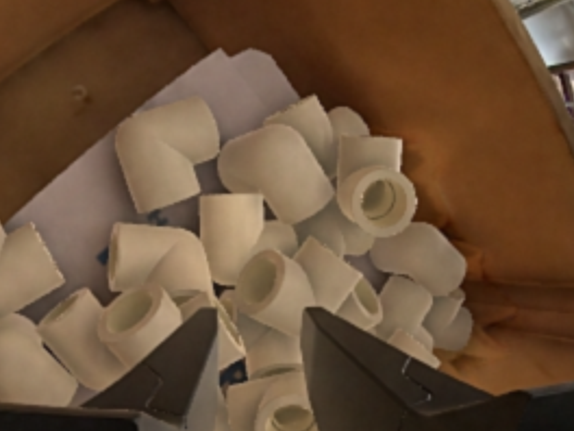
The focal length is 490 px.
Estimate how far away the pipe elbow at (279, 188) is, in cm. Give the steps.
True size ~ 5.2 cm
Edges: (245, 133), (300, 221)
Size in pixels = sqrt((300 - 245)**2 + (221 - 133)**2) = 104 px
Distance from the camera = focal length * true size / size in pixels = 490 * 5.2 / 104 = 24.5 cm
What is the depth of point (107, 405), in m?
0.061
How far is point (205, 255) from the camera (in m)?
0.241
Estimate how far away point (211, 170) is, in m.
0.266
